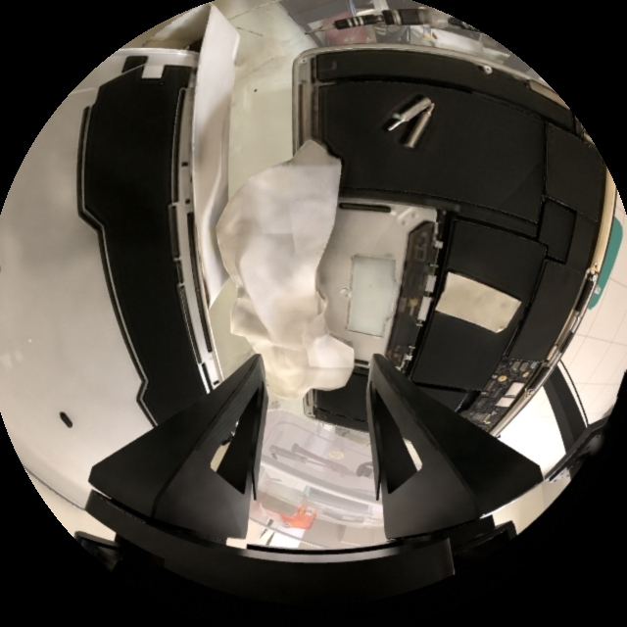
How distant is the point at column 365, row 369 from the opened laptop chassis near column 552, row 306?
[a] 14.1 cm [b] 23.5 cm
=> a
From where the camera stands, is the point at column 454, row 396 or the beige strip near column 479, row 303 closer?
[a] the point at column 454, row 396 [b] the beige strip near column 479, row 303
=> b
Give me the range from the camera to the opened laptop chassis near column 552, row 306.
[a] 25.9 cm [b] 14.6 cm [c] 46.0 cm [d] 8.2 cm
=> d
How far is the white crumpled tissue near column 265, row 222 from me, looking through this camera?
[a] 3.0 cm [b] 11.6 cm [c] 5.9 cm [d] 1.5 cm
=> b
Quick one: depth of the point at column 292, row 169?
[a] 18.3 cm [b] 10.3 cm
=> b
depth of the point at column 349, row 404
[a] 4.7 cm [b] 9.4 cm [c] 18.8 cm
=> c
